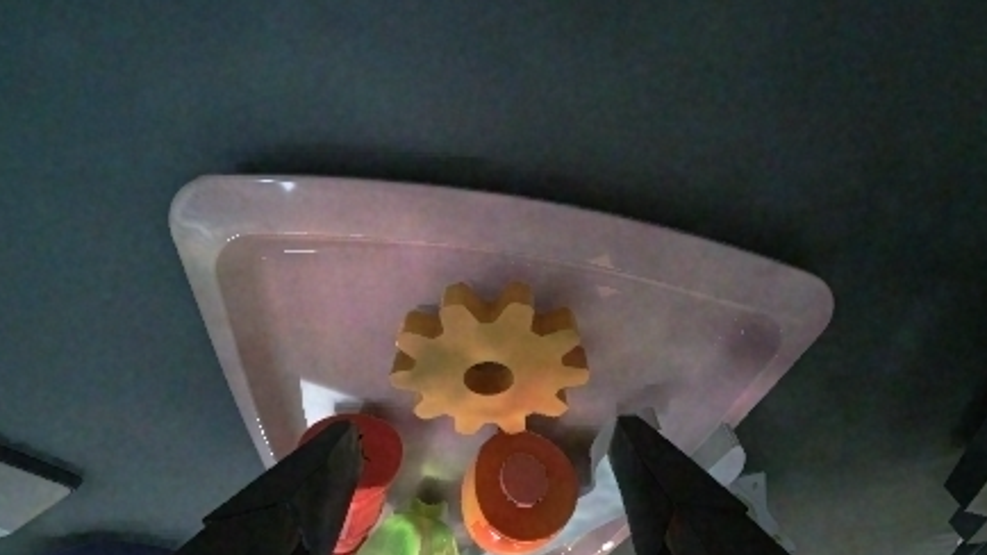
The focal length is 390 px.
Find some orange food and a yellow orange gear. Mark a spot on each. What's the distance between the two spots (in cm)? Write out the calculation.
Orange food: at (533, 508), depth ≈ 11.9 cm
Yellow orange gear: at (440, 346), depth ≈ 10.0 cm
Difference across the image ≈ 5.6 cm
Depth difference = 11.9 − 10.0 = 1.9 cm
Distance = √(difference across the image² + depth difference²) = √(5.6² + 1.9²) = 5.9 cm
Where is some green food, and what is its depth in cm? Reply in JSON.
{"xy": [426, 540], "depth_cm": 15.2}
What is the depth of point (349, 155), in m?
0.081
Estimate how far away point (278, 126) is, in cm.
7.7
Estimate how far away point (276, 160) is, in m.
0.082
